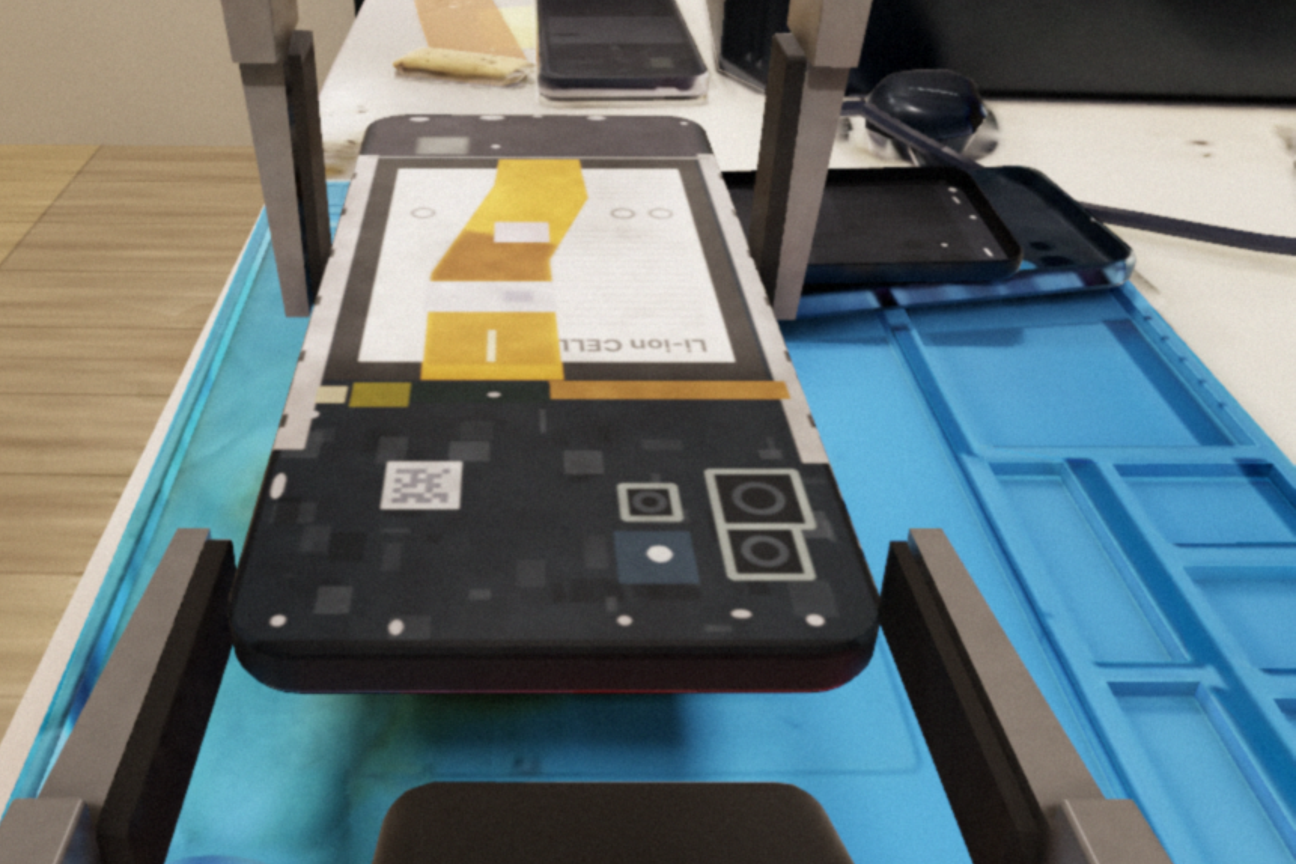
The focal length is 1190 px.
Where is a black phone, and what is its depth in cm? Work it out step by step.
Position in the image: (617, 27)
Edge pixels: (536, 42), (693, 42)
Size in the image = 693 - 536 = 157 px
True size ≈ 8.1 cm
Depth = focal length × true size / size in the image = 1190 × 8.1 / 157 = 61.4 cm
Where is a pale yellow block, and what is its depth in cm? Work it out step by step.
Position in the image: (447, 62)
Edge pixels: (397, 59), (526, 73)
Size in the image = √((526 - 397)² + (73 - 59)²) = 130 px
True size ≈ 6.7 cm
Depth = focal length × true size / size in the image = 1190 × 6.7 / 130 = 61.3 cm
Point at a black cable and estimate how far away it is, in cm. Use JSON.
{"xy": [1209, 232], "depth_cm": 43.2}
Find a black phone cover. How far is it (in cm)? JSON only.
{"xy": [924, 240], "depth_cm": 40.5}
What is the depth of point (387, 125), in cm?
25.8
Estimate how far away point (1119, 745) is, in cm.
24.1
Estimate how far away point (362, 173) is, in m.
0.236
